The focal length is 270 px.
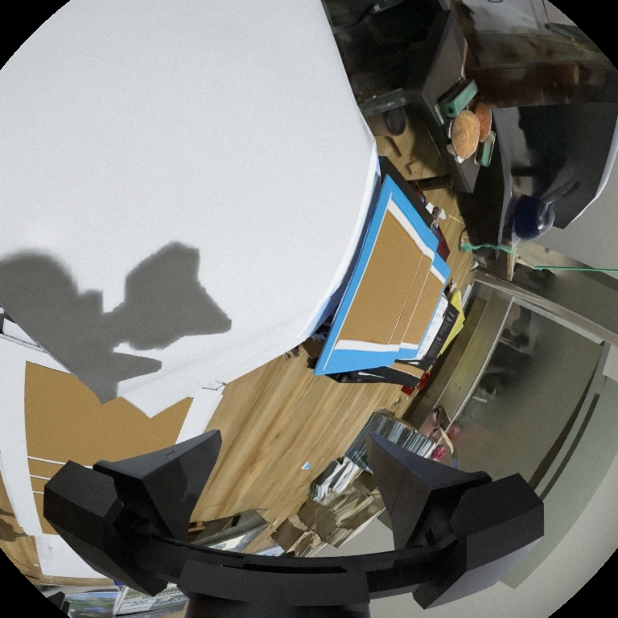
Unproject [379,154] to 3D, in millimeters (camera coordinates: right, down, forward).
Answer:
(144, -314, 475)

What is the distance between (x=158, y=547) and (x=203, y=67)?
22.5 cm

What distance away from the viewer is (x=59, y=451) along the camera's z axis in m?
0.225

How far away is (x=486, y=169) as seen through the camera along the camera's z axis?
49.9 cm

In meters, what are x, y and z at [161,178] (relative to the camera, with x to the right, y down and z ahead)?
(-0.076, -0.067, 0.113)

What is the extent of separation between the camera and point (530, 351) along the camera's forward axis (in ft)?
3.305

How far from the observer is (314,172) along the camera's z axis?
0.640ft

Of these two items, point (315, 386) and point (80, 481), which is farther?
point (315, 386)

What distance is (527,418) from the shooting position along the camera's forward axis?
905mm

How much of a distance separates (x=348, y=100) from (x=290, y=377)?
1.661ft

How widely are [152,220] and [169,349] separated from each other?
0.307ft

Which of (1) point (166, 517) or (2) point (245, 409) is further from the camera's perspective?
(2) point (245, 409)

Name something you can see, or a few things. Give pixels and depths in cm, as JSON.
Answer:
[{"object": "blue edged brown cover", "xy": [393, 308], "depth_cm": 38.4}]

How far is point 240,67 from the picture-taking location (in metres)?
0.113

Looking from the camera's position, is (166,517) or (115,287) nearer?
(166,517)

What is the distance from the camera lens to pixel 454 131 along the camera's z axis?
0.216m

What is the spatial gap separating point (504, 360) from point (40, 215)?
152.0 centimetres

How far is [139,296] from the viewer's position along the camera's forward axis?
132 mm
